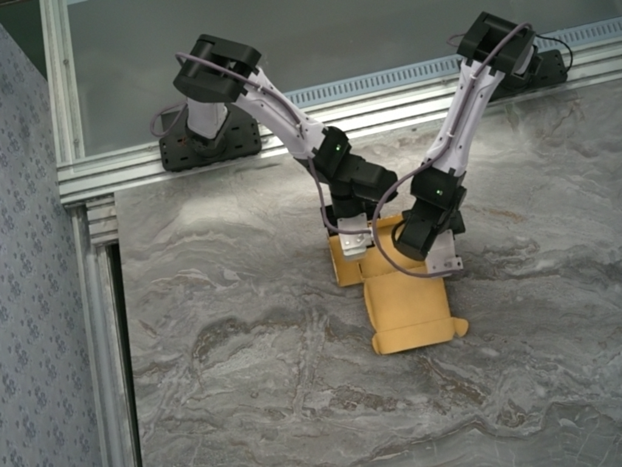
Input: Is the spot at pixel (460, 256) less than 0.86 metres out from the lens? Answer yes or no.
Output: no
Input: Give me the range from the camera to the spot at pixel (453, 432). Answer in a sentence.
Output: Its depth is about 1.70 metres.
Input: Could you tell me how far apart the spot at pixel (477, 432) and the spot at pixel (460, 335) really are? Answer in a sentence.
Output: It comes to 0.18 metres.
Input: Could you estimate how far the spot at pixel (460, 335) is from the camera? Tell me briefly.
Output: Roughly 1.75 metres from the viewpoint.
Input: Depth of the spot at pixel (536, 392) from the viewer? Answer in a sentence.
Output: Its depth is about 1.71 metres.
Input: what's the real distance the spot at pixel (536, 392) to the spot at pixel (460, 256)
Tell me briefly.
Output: Roughly 0.28 metres in a straight line.
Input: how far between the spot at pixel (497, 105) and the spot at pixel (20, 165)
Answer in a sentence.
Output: They're about 0.91 metres apart.
